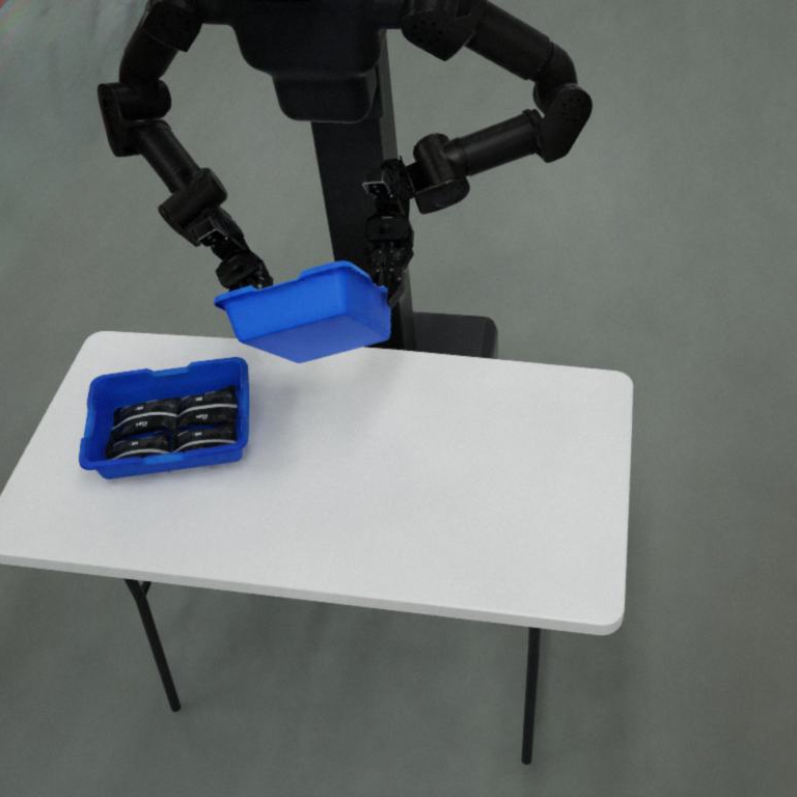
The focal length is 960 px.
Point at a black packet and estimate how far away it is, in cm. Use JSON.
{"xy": [134, 416], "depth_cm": 192.8}
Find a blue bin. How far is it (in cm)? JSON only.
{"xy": [327, 318], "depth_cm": 152.0}
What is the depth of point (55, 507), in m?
1.835
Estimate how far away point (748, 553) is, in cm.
255.4
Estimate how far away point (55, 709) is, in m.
2.378
